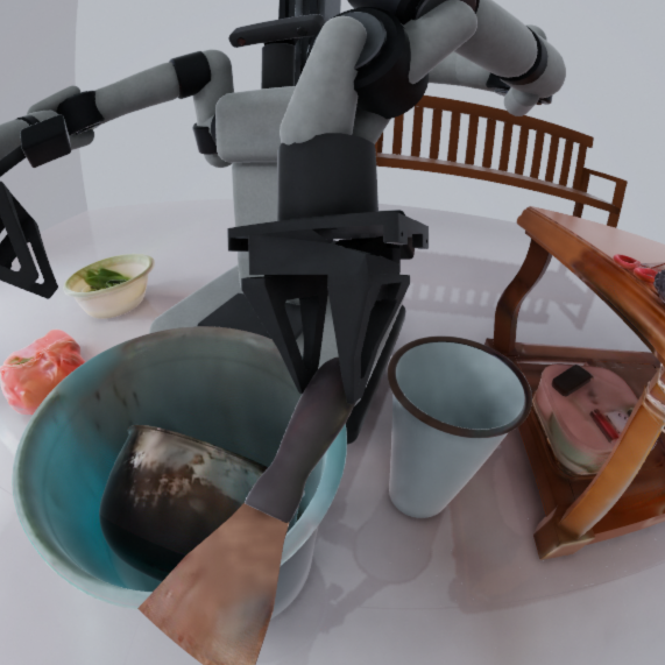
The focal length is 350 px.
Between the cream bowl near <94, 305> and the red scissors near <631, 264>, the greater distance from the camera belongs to the cream bowl.
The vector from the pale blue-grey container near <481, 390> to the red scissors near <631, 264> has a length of 29.9 cm.
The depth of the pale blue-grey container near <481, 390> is 49.9 cm.
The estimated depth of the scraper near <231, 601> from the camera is 12.5 cm.
